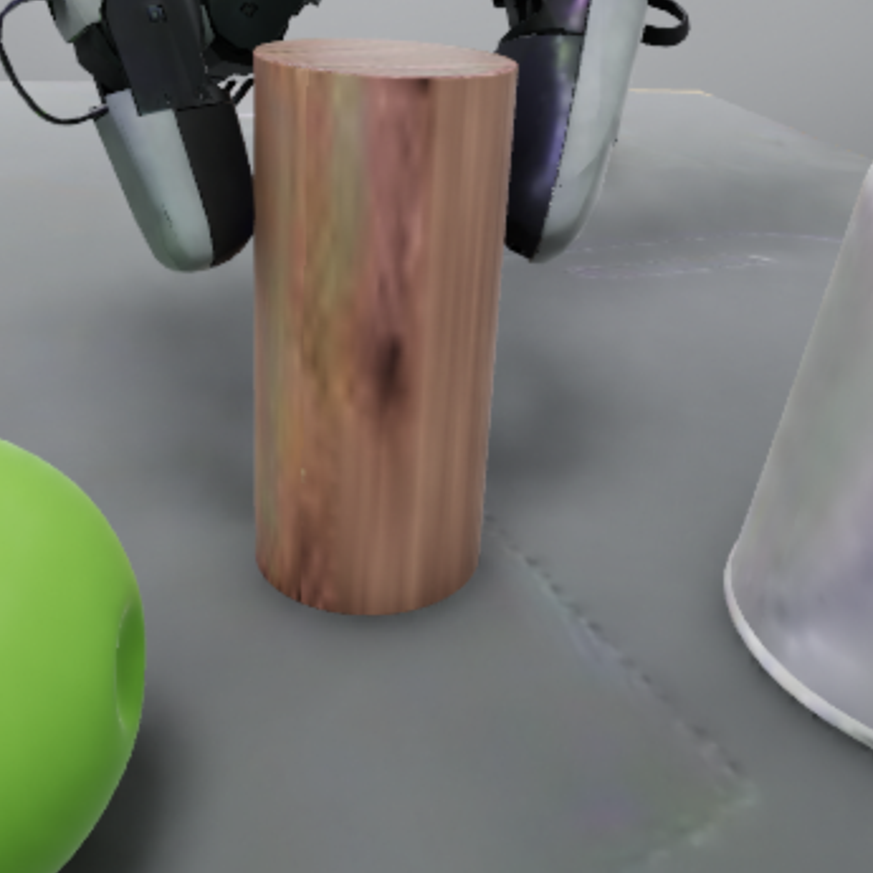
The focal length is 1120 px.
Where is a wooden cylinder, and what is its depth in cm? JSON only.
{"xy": [401, 218], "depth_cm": 17.9}
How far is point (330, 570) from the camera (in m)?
0.202
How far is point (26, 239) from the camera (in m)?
0.399
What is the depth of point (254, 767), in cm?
16.8
